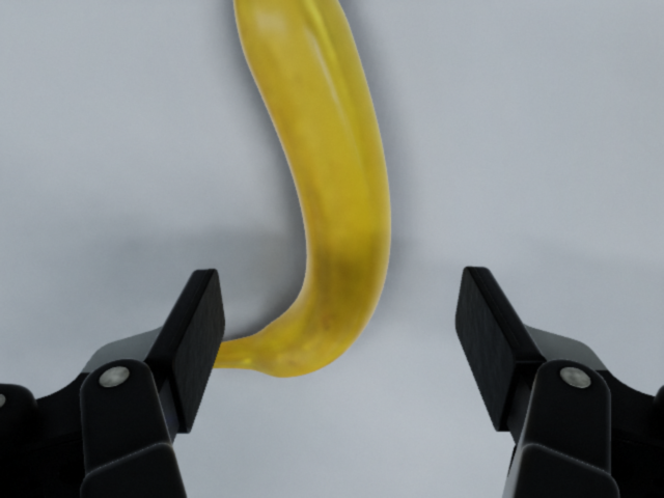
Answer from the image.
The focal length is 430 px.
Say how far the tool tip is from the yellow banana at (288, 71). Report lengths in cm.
roughly 6.7 centimeters

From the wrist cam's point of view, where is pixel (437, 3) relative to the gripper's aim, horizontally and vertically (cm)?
3.5 centimeters right and 7.5 centimeters up

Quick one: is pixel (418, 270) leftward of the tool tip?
no

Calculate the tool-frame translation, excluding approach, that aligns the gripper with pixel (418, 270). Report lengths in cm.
3.9 centimeters right and 3.6 centimeters down

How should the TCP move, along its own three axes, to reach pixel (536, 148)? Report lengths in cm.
8.2 centimeters right, 2.3 centimeters up and 6.7 centimeters forward

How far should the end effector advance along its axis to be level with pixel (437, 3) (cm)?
roughly 6.8 centimeters

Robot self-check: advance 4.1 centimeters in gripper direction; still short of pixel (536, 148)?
yes

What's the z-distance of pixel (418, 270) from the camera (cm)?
roughly 20.5 centimeters

